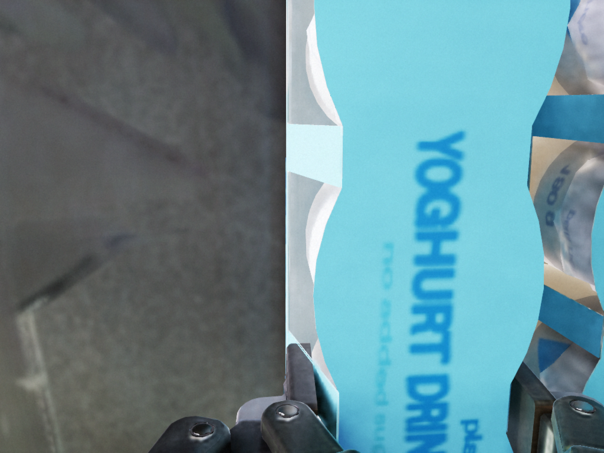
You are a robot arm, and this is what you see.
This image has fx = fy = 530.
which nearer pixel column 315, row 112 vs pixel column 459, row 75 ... Pixel column 459, row 75
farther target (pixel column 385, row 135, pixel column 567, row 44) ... Pixel column 567, row 44
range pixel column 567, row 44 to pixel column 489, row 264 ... 8.6 cm
